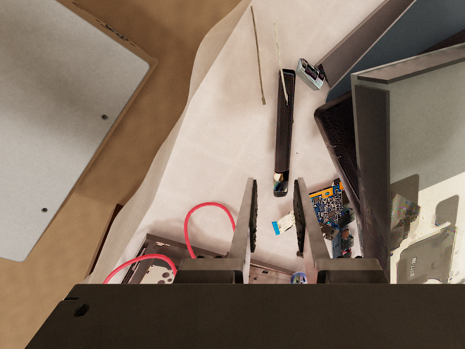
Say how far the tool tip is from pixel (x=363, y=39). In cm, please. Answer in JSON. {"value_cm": 13.9}
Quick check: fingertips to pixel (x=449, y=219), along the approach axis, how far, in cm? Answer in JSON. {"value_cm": 0.8}
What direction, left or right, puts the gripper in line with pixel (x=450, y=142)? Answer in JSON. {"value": "right"}
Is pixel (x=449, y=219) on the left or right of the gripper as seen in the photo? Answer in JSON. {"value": "right"}
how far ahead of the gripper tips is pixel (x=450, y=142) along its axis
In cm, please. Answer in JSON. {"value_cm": 0.7}
